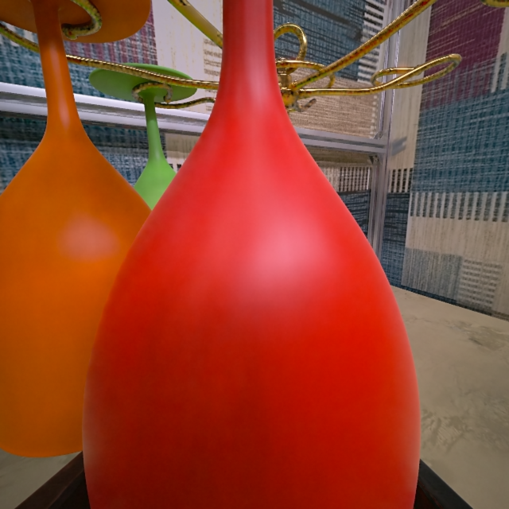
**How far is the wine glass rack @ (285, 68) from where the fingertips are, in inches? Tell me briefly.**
From the end effector fingertips to the wine glass rack @ (285, 68) it is 7 inches.

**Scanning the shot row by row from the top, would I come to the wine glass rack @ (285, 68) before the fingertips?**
Yes.

